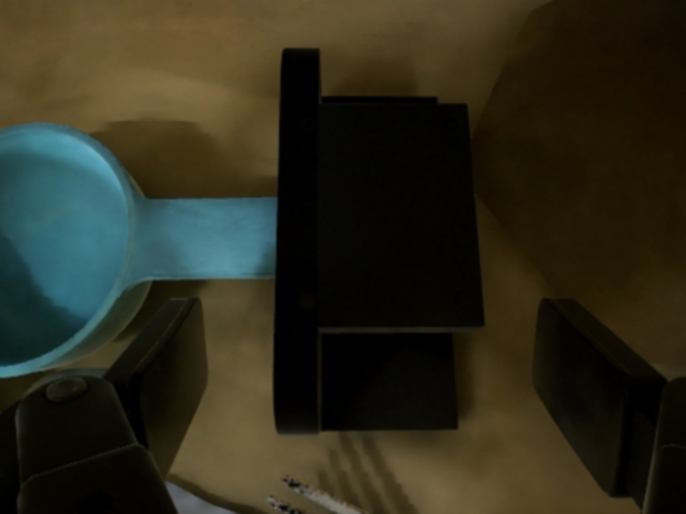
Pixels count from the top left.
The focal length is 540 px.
pixel (468, 147) distance to camera = 0.128 m
viewer distance to pixel (418, 18) = 0.191 m
pixel (678, 44) depth from viewpoint = 0.174 m
less depth (pixel (439, 388) vs pixel (429, 204)) = pixel (429, 204)
